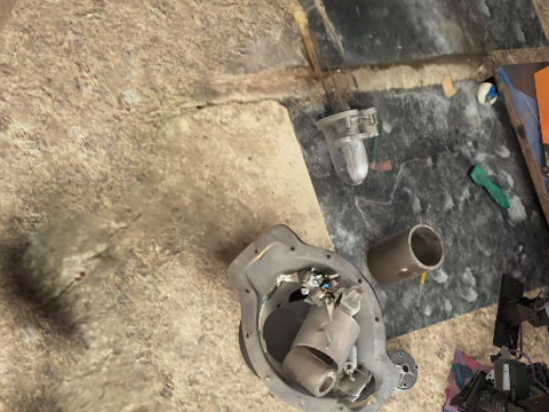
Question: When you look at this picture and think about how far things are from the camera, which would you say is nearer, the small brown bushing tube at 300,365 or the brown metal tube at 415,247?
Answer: Comparing how far the small brown bushing tube at 300,365 and the brown metal tube at 415,247 are from the camera, the nearer is the small brown bushing tube.

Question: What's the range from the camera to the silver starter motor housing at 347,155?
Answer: Looking through the camera, the silver starter motor housing at 347,155 is about 238 centimetres away.

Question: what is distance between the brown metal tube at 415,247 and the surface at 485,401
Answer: The vector from the brown metal tube at 415,247 to the surface at 485,401 has a length of 40 centimetres.

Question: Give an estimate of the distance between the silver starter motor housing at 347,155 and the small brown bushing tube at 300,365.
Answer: Measured point to point, the silver starter motor housing at 347,155 and the small brown bushing tube at 300,365 are 58 centimetres apart.

